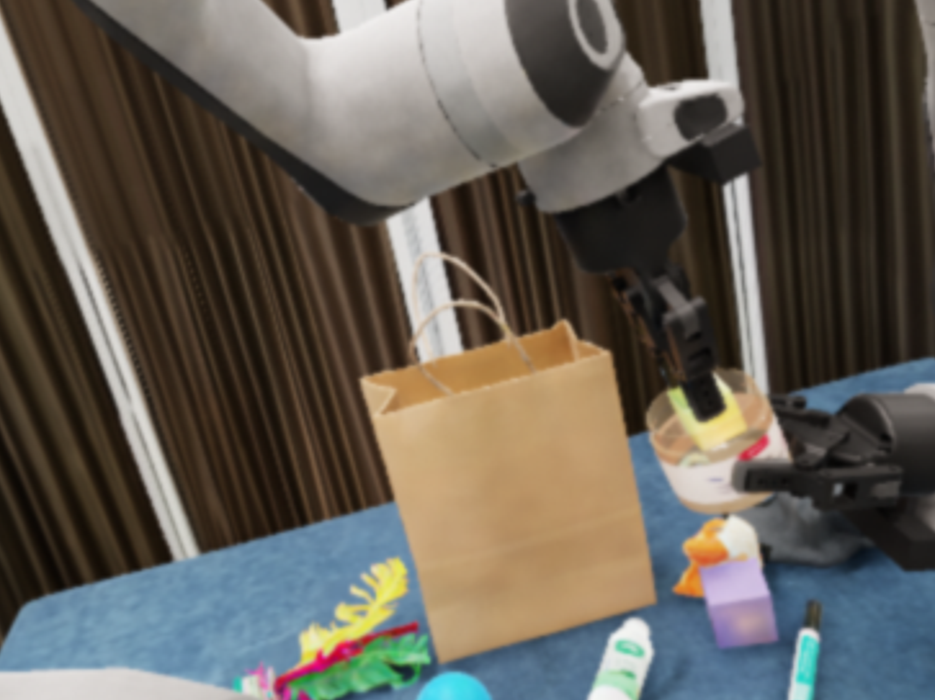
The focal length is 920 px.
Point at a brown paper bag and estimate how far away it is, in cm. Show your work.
Location: (500, 479)
Edge pixels: (386, 471), (620, 406)
Apparent size = √((620 − 386)² + (471 − 406)²) = 243 px
True size ≈ 20.8 cm
Depth = focal length × true size / apparent size = 920 × 20.8 / 243 = 78.7 cm
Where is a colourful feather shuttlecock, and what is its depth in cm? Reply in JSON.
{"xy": [356, 662], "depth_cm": 83.9}
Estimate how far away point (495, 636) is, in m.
0.849
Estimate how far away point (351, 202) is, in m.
0.487
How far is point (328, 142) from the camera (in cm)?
46.1
